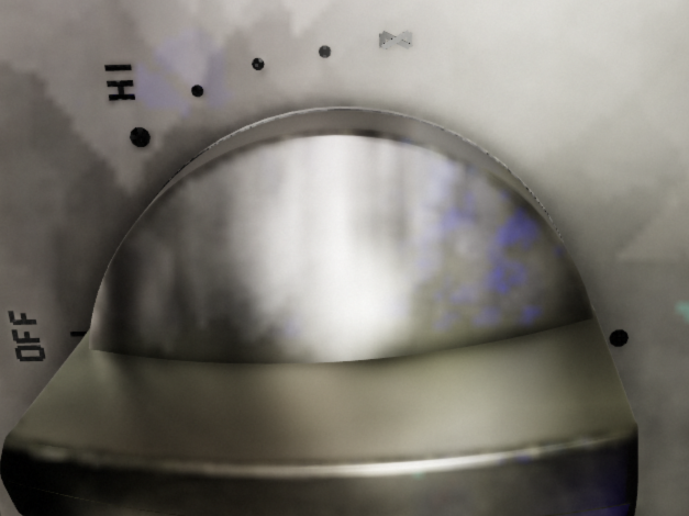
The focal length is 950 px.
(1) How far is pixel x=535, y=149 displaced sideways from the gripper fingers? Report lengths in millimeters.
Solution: 20 to the right
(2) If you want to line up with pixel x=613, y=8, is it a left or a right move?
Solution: right
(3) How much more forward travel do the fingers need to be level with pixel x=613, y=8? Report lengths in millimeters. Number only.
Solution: 15
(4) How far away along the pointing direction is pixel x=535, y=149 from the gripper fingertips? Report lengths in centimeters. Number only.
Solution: 1.6
